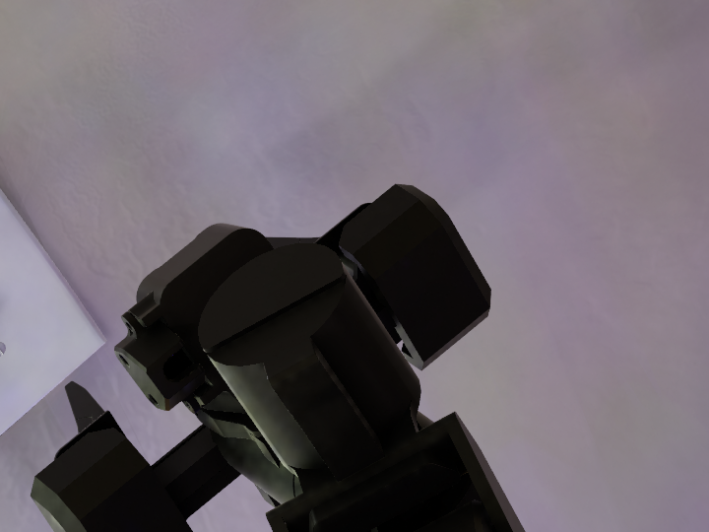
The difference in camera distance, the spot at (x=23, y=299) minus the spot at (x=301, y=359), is 1.1 ft.
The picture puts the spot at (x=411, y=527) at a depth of 5.9 ft.
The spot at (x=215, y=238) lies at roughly 6.1 ft from the camera.
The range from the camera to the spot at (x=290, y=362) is 5.7 ft.
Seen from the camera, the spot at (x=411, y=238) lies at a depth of 6.2 ft.
